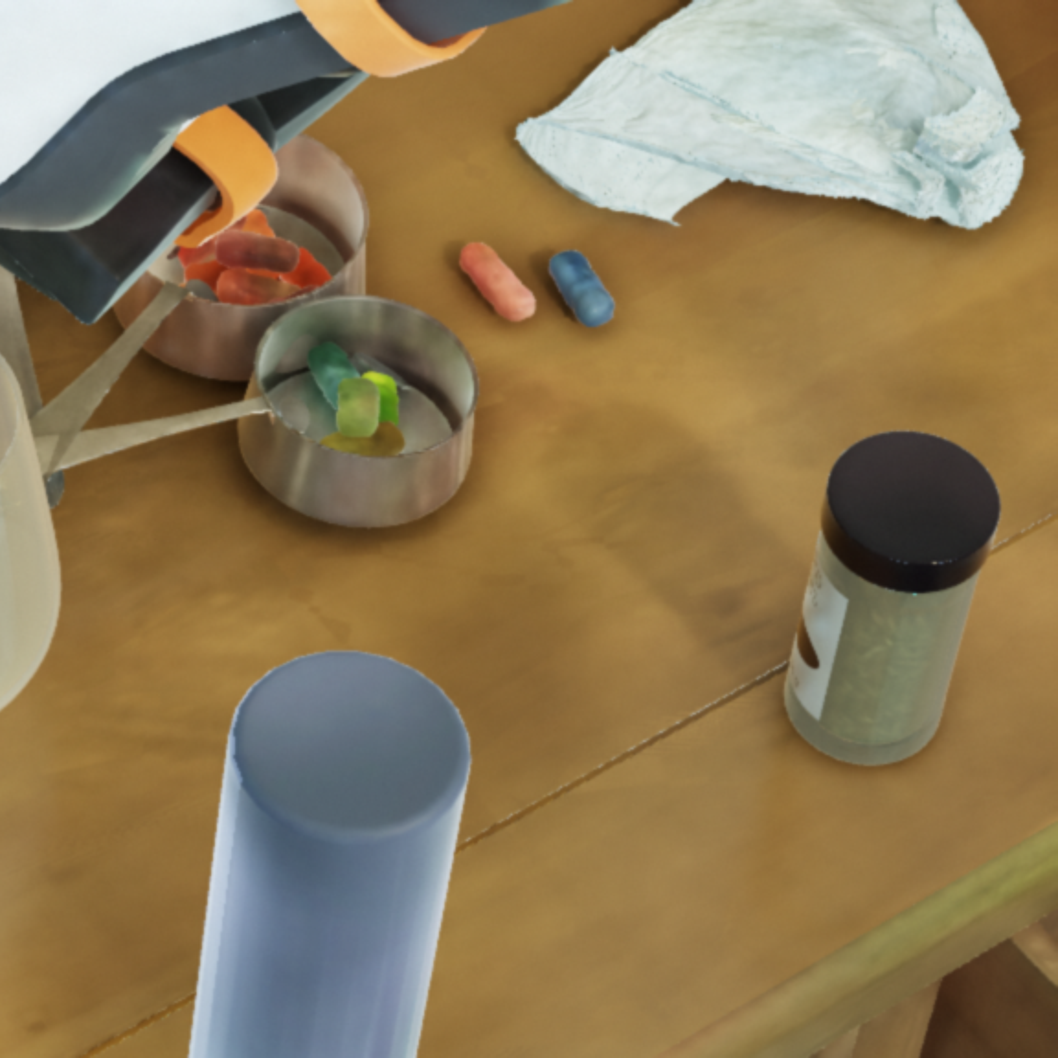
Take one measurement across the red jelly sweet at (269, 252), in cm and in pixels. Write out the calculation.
True size ≈ 2.3 cm
Edge pixels: (215, 246), (299, 256)
Apparent size = √((299 - 215)² + (256 - 246)²) = 85 px
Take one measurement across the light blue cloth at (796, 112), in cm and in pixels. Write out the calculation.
True size ≈ 13.4 cm
Edge pixels: (553, 109), (1017, 115)
Apparent size = √((1017 - 553)² + (115 - 109)²) = 464 px
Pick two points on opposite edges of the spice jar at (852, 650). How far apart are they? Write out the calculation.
True size ≈ 4.1 cm
Edge pixels: (795, 637), (951, 675)
Apparent size = √((951 - 795)² + (675 - 637)²) = 161 px
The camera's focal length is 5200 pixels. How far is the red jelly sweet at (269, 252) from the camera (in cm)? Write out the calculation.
Depth = focal length · true size / apparent size = 5200 · 2.3 / 85 = 140.7 cm
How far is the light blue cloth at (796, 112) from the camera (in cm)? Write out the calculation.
Depth = focal length · true size / apparent size = 5200 · 13.4 / 464 = 150.2 cm
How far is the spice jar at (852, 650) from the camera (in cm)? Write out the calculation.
Depth = focal length · true size / apparent size = 5200 · 4.1 / 161 = 132.4 cm
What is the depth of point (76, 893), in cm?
133.1
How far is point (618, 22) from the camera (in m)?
1.537
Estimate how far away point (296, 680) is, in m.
0.695
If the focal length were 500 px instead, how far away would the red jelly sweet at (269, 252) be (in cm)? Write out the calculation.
Depth = focal length · true size / apparent size = 500 · 2.3 / 85 = 13.5 cm
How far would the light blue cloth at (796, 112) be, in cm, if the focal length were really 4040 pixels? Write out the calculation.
Depth = focal length · true size / apparent size = 4040 · 13.4 / 464 = 116.7 cm
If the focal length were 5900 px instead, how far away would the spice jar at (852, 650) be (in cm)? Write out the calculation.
Depth = focal length · true size / apparent size = 5900 · 4.1 / 161 = 150.2 cm
